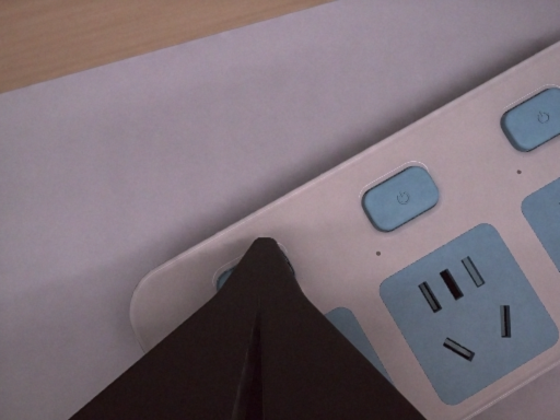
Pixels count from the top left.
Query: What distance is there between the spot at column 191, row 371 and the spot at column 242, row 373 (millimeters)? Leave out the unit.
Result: 6
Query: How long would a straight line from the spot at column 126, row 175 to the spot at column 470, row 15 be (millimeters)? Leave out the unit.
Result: 123
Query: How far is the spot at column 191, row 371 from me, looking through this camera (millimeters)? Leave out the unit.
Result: 61
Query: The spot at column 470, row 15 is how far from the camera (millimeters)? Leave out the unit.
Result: 162
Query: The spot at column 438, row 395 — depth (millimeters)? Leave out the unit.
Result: 119
